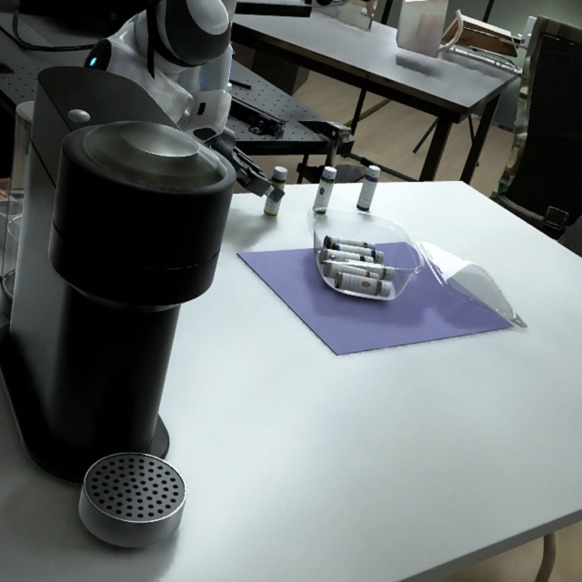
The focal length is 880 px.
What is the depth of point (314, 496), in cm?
85.3
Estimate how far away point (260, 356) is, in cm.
104.6
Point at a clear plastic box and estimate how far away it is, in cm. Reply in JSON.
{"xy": [341, 221], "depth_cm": 134.9}
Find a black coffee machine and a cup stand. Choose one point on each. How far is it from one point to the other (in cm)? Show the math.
Black coffee machine: pixel (154, 236), depth ≈ 66.2 cm
Cup stand: pixel (118, 534), depth ≈ 72.0 cm
Gap across the image ≈ 24.2 cm
Depth gap = 72.0 - 66.2 = 5.8 cm
Straight-line distance = sqrt(gap across the image^2 + depth gap^2) = sqrt(24.2^2 + 5.8^2) = 24.9 cm
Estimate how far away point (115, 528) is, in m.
0.718
